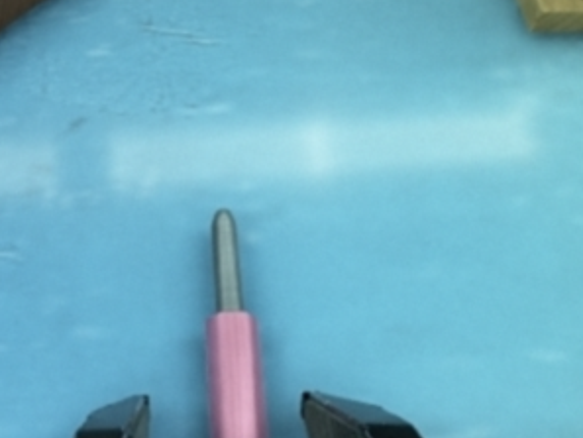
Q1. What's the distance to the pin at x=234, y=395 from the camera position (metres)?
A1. 0.097 metres

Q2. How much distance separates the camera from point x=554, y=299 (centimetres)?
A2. 13.7 centimetres

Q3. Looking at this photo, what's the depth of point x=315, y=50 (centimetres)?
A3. 17.7 centimetres

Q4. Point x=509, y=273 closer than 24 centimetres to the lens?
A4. Yes

